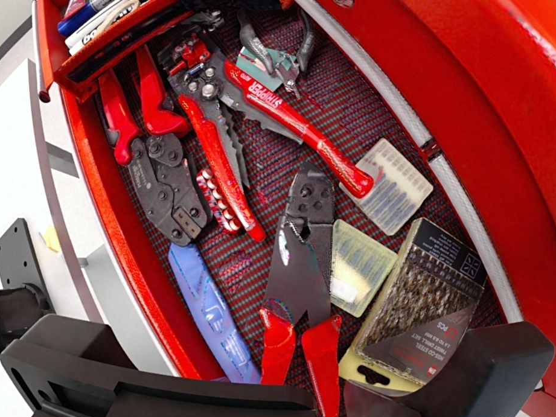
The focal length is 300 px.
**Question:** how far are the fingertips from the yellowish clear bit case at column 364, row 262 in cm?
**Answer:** Something like 9.4 centimetres.

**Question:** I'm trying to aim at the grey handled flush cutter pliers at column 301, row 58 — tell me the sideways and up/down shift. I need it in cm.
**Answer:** 0.8 centimetres right and 18.3 centimetres up to line up with the grey handled flush cutter pliers at column 301, row 58.

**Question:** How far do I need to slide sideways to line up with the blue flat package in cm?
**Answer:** My estimate is 5.3 centimetres left.

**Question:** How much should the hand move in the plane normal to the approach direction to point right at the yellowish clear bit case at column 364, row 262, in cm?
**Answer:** Aligning the claw with the yellowish clear bit case at column 364, row 262 in the gripper frame takes 4.9 centimetres right and 4.2 centimetres up.

